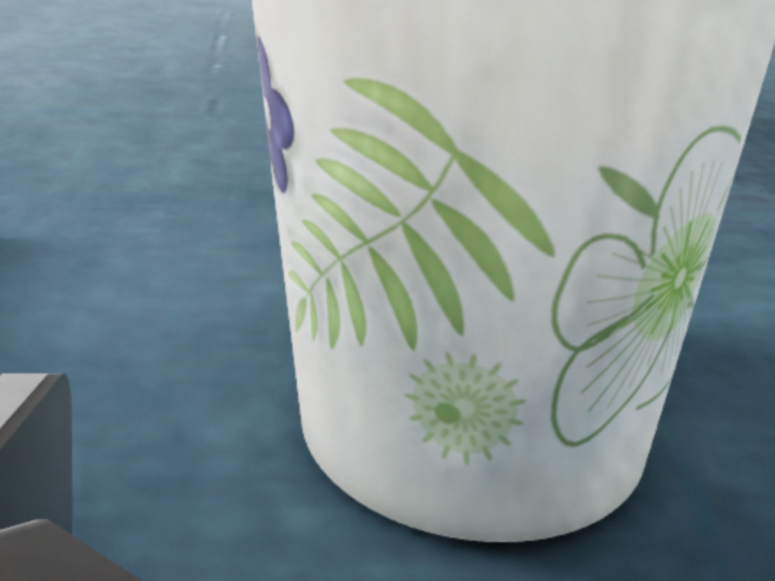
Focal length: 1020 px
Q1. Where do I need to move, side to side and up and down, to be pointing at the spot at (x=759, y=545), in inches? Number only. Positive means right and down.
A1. (1.7, 0.7)

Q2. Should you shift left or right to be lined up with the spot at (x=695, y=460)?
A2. right

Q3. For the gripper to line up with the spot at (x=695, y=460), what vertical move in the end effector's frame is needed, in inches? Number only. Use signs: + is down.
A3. 0.5

